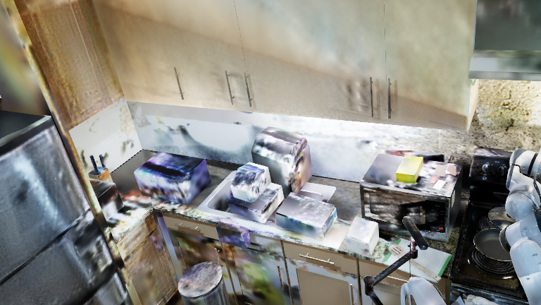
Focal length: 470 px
[request] Which is closest to the camera between the microwave seen at [401, 199] and the rectangular box seen at [186, 185]?
[reply] The microwave.
[request] Can you estimate how wide the rectangular box seen at [186, 185] actually is? Roughly is fine.
[reply] 1 ft.
[request] What's the z-distance of the yellow box seen at [415, 163] from the camera? Roughly is fine.
[reply] 8 ft.
[request] Let me know whether the white container exceeds 0.4 ft in width. (yes/no)
[reply] Yes.
[request] Could you tell me whether the yellow box seen at [415, 163] would fit into a gap 0.8 ft wide? (yes/no)
[reply] Yes.
